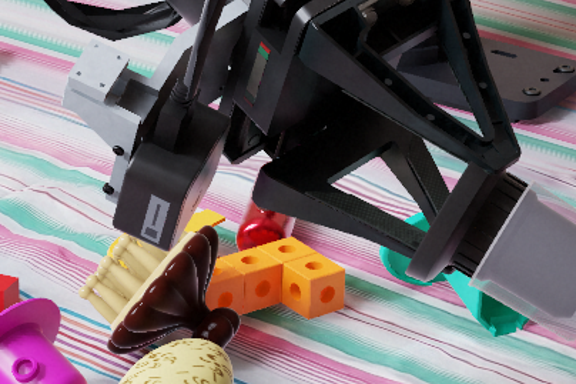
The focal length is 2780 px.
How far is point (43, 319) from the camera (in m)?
1.128
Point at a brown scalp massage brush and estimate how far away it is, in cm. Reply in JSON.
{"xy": [134, 301], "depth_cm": 115.7}
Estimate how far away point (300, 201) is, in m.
1.025
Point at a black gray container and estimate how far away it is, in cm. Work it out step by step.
Position in the image: (551, 253)
Opposite edges: (495, 299), (554, 194)
Size in the image = sqrt((554 - 495)^2 + (299 - 194)^2) = 120 px
Actual size ≈ 4.3 cm
Depth = focal length * actual size / size in the image = 2780 * 4.3 / 120 = 99.6 cm
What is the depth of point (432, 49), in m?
1.467
